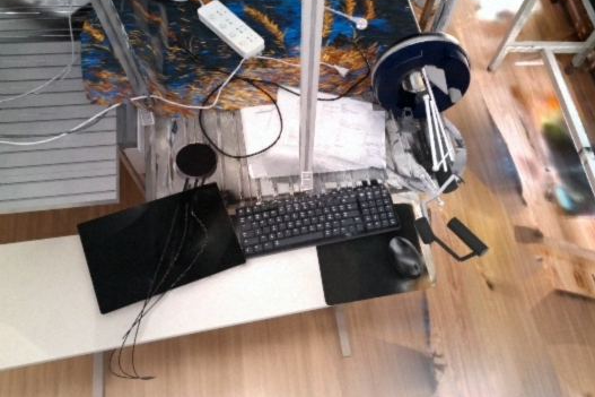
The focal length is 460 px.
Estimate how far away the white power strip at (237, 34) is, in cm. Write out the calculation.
Physical span ~ 22.3 cm
Edge pixels: (202, 4), (261, 55)
Apparent span = sqrt((261 - 202)**2 + (55 - 4)**2) = 78 px
Depth = focal length * physical span / apparent span = 460 * 22.3 / 78 = 131.5 cm
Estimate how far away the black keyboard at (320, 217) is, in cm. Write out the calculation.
Physical span ~ 38.3 cm
Edge pixels: (239, 234), (394, 203)
Apparent span = sqrt((394 - 239)**2 + (234 - 203)**2) = 158 px
Depth = focal length * physical span / apparent span = 460 * 38.3 / 158 = 111.5 cm
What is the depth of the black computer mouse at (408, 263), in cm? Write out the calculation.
Physical span ~ 11.3 cm
Edge pixels: (392, 238), (418, 277)
Apparent span = sqrt((418 - 392)**2 + (277 - 238)**2) = 47 px
Depth = focal length * physical span / apparent span = 460 * 11.3 / 47 = 110.6 cm
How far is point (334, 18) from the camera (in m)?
1.394
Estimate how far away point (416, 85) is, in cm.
108.4
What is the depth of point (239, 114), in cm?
121.1
